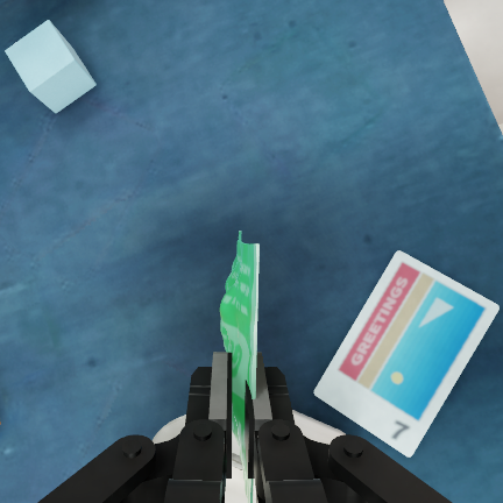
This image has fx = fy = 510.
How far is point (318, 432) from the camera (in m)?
0.36
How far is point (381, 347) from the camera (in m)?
0.42
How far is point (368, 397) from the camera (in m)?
0.42
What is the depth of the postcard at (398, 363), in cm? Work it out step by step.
True size ≈ 14.2 cm
Opposite edges: (361, 426), (449, 277)
Apparent size = √((449 - 361)² + (426 - 277)²) = 173 px
Depth = focal length · true size / apparent size = 510 · 14.2 / 173 = 41.9 cm
